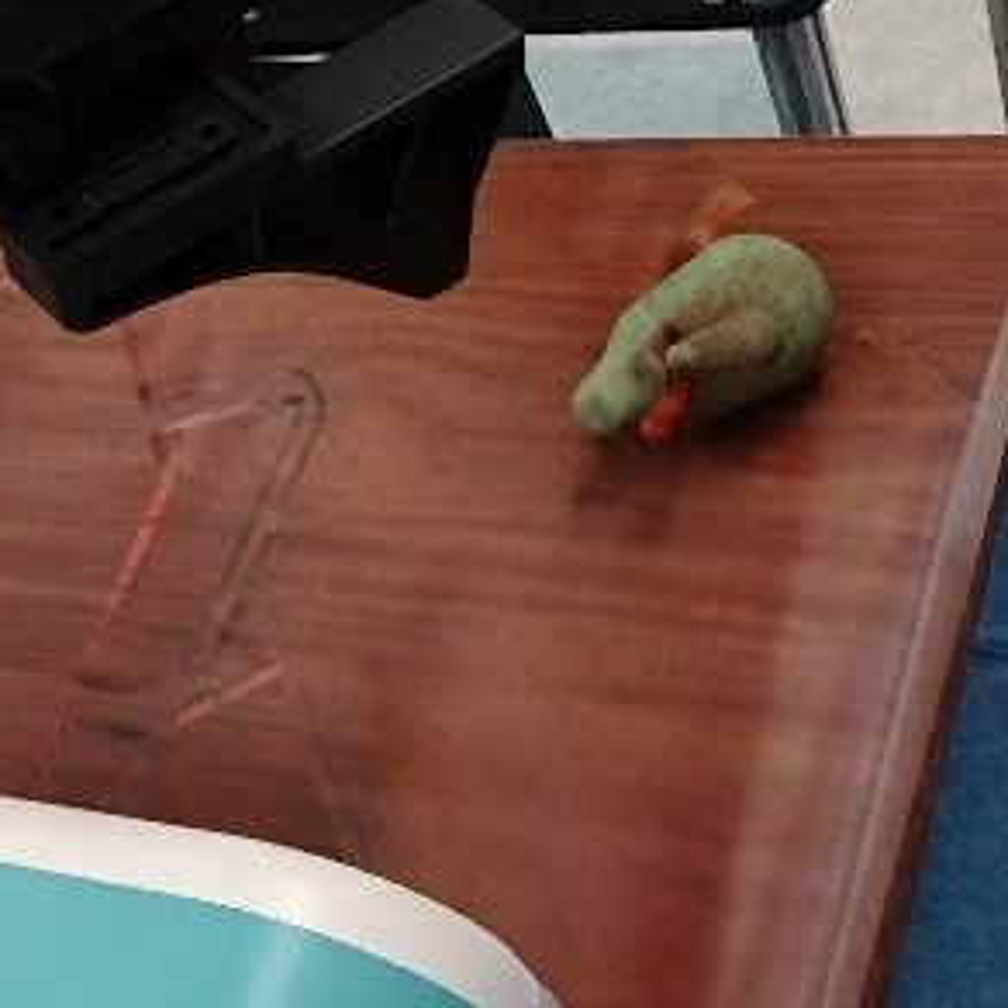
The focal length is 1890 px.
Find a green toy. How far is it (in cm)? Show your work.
Location: (699, 367)
Endpoints: (592, 434), (817, 266)
Size in the image = sqrt((817 - 592)^2 + (434 - 266)^2) = 281 px
True size: about 6.8 cm
Distance from the camera = focal length * true size / size in the image = 1890 * 6.8 / 281 = 45.7 cm
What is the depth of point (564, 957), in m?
0.404
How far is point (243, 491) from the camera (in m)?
0.510
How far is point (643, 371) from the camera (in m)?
0.452
